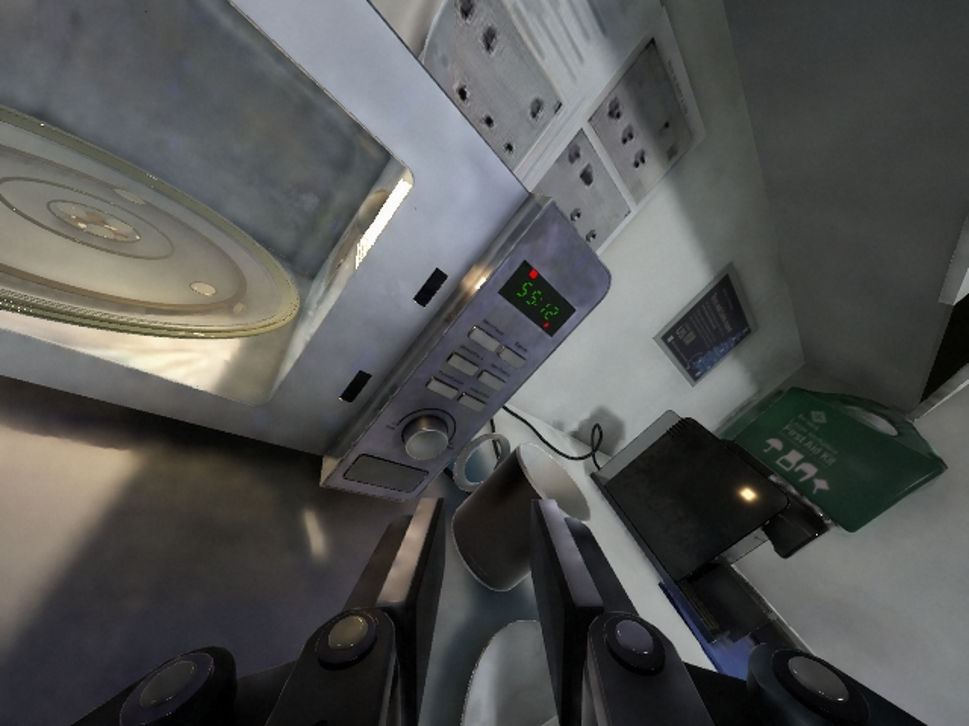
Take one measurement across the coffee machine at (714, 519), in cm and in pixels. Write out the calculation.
True size ≈ 25.6 cm
Endpoints: (655, 569), (773, 471)
Size in pixels = √((773 - 655)² + (569 - 471)²) = 153 px
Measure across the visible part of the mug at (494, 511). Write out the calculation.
True size ≈ 12.7 cm
Endpoints: (455, 546), (556, 459)
Size in pixels = √((556 - 455)² + (546 - 459)²) = 133 px
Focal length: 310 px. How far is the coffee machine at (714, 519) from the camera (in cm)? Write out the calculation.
Depth = focal length × true size / size in pixels = 310 × 25.6 / 153 = 51.9 cm
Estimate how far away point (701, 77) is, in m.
0.456
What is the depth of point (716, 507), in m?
0.518
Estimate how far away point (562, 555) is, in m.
0.062
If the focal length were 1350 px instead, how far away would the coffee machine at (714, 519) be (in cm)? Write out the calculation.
Depth = focal length × true size / size in pixels = 1350 × 25.6 / 153 = 225.9 cm
